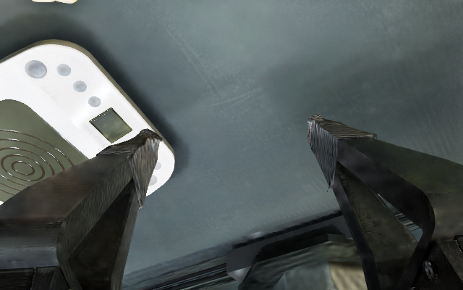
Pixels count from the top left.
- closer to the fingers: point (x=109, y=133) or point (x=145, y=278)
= point (x=109, y=133)
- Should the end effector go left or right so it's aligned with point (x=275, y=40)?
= right
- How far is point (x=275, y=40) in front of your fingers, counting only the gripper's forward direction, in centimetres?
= 11.1
